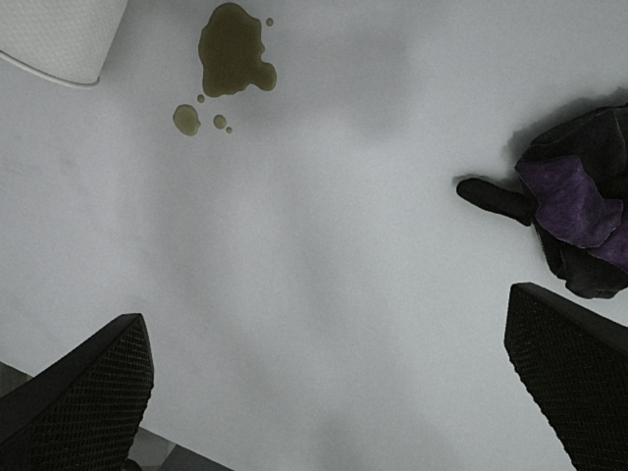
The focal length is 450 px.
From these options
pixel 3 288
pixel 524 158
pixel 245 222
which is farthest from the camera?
pixel 3 288

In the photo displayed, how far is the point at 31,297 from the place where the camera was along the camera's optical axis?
386mm

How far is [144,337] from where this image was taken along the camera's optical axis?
120 millimetres

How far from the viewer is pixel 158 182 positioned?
0.313 meters

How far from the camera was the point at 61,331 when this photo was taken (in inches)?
15.33

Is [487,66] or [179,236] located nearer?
[487,66]

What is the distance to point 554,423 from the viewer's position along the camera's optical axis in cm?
10.7

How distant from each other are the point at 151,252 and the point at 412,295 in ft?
0.633

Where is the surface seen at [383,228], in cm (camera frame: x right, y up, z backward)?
(4.3, 0.5, -28.0)

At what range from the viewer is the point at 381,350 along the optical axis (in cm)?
30.9

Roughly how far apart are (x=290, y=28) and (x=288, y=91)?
0.113 feet

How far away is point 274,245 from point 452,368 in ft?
0.477

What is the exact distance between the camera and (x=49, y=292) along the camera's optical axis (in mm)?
378

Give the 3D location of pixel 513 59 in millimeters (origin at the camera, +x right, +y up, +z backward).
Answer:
(103, 91, -231)

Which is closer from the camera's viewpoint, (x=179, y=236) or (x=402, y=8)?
(x=402, y=8)

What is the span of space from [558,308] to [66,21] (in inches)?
10.03

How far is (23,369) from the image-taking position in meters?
0.421

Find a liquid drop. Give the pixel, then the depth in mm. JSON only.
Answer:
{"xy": [189, 125], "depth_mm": 291}
